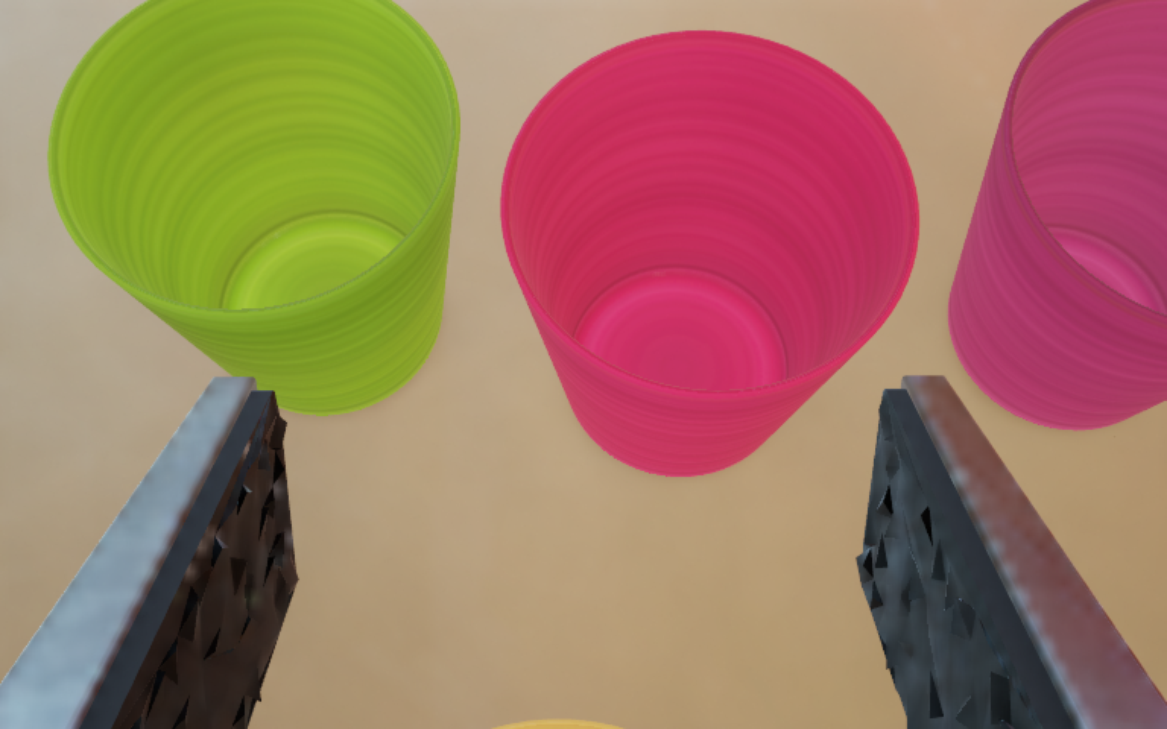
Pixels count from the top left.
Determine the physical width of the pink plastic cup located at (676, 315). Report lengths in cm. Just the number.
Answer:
7.8
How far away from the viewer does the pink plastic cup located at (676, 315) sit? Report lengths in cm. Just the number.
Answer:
31.2
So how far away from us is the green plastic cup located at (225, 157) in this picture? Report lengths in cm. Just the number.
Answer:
28.9
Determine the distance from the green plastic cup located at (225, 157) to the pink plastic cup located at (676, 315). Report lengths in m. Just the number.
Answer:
0.111
